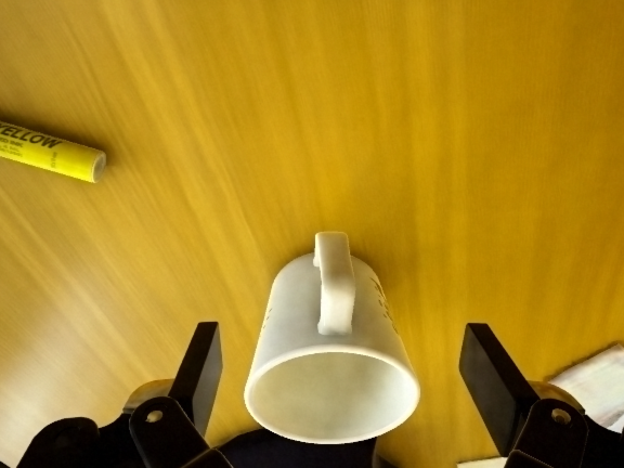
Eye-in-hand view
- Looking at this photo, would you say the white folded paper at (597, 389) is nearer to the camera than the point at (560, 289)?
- no
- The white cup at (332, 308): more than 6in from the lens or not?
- yes
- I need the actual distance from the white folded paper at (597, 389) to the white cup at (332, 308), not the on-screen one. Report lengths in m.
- around 0.312m
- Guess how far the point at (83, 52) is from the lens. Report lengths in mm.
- around 193mm
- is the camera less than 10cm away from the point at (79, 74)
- no
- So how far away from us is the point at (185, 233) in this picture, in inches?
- around 10.3in
